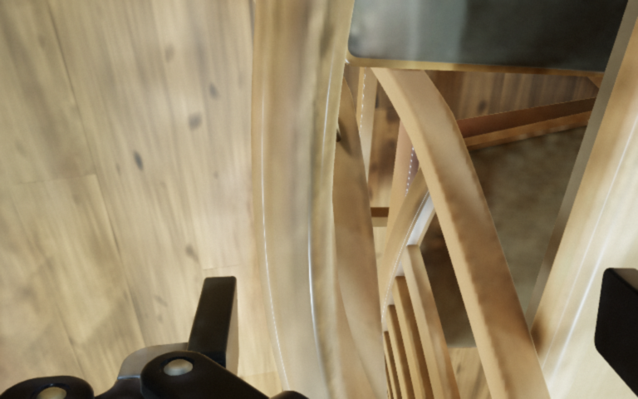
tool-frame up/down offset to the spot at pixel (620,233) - Down: 6.5 cm.
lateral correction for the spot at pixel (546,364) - Right: 15.3 cm.
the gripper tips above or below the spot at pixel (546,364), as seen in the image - Above.
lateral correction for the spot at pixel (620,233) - Right: 16.6 cm.
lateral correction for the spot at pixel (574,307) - Right: 15.7 cm.
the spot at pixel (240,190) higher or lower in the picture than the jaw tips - Higher.
